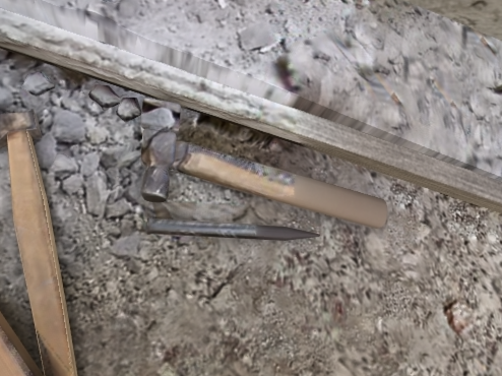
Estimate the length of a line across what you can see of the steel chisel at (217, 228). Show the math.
Actual size ≈ 19.1 cm
Edges: (146, 225), (320, 234)
Apparent size = √((320 - 146)² + (234 - 225)²) = 174 px
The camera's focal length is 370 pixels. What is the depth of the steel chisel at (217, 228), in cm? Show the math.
Depth = focal length × actual size / apparent size = 370 × 19.1 / 174 = 40.6 cm
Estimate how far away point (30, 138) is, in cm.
37.1
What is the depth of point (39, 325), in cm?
32.3
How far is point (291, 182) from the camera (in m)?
0.401
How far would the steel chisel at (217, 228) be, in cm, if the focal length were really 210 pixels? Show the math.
Depth = focal length × actual size / apparent size = 210 × 19.1 / 174 = 23.1 cm
